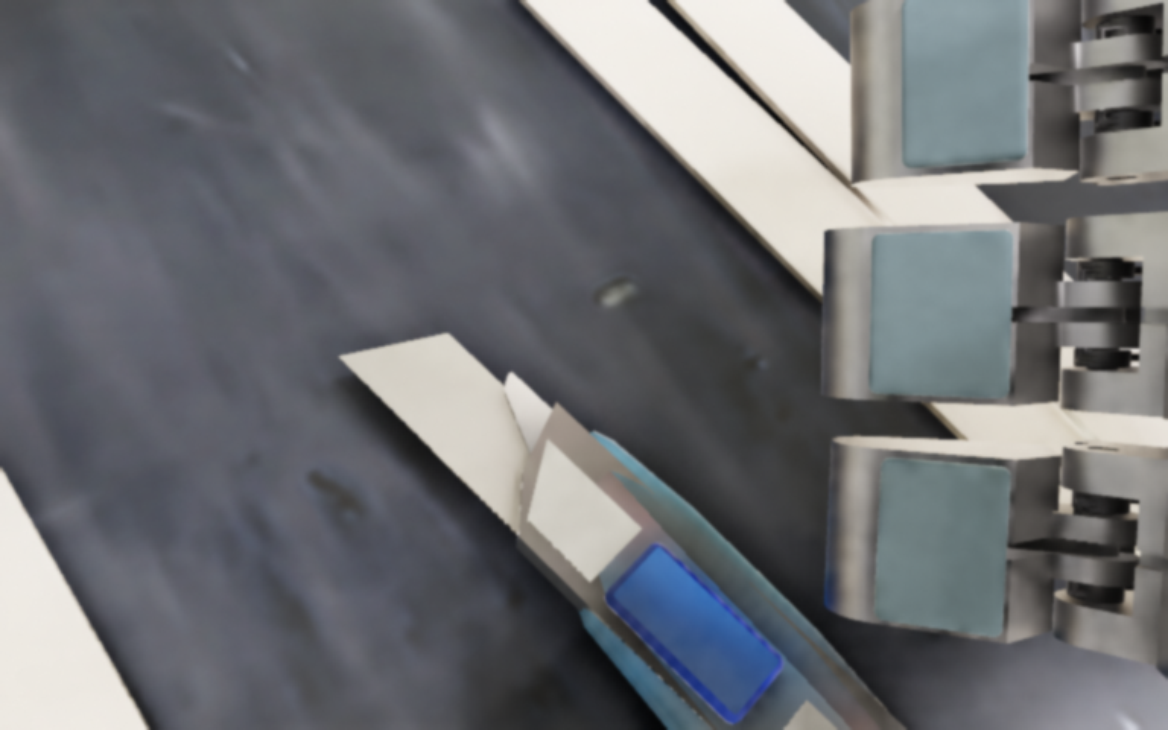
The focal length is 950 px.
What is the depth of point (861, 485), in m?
0.131
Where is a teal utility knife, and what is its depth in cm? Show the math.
Position in the image: (642, 572)
Endpoints: (564, 595), (677, 494)
Size in pixels = sqrt((677 - 564)**2 + (595 - 494)**2) = 152 px
Physical size ~ 2.7 cm
Depth = focal length * physical size / size in pixels = 950 * 2.7 / 152 = 16.9 cm
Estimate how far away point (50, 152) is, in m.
0.199
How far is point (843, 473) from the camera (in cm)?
13.3
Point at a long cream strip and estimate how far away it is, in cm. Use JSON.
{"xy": [657, 85], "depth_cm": 22.3}
